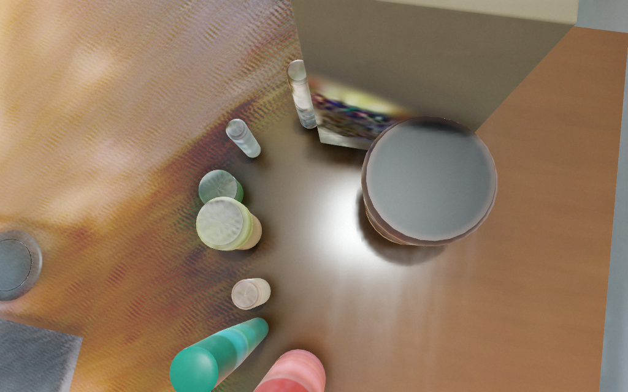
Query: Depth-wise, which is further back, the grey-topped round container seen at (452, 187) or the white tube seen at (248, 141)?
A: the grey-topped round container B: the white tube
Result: B: the white tube
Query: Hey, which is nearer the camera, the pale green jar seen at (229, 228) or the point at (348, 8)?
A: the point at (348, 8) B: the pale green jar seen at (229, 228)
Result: A: the point at (348, 8)
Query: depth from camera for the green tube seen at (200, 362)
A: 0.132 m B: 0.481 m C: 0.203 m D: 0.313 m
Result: C: 0.203 m
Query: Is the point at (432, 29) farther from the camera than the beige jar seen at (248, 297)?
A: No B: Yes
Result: A: No
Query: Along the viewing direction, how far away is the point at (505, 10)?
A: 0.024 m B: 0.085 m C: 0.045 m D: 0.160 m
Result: D: 0.160 m
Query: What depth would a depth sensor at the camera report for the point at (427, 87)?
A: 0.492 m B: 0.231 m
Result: B: 0.231 m
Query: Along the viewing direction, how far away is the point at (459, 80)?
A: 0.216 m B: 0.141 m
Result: A: 0.216 m
